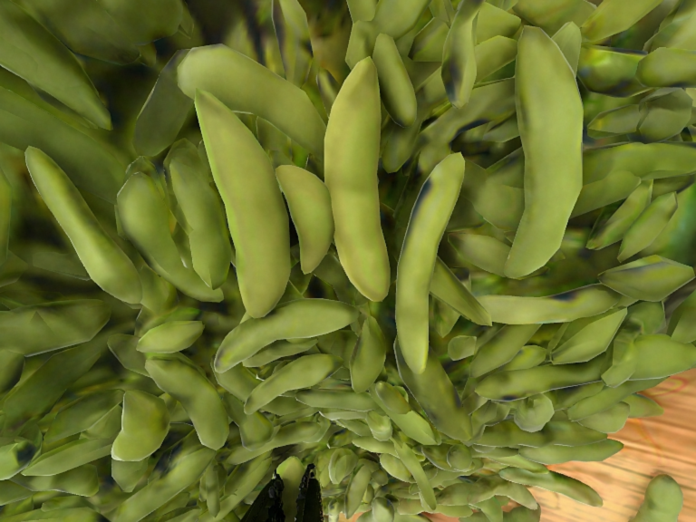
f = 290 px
How far off is the heaped pod at (555, 378) from the green edamame pod at (668, 507)? Measure in meters.
0.130 m.

Where along the depth axis is pixel (194, 256), counting from the camera? Measure in meters.
0.079 m.

From the camera, how far is the heaped pod at (555, 378)? Measure in meters.
0.080 m.

How much deeper does the green edamame pod at (668, 507) sit in the image than pixel (396, 188)? Measure in meters.
0.039 m.

At what distance from the camera does pixel (283, 206) appear? Measure in meters.
0.071 m.

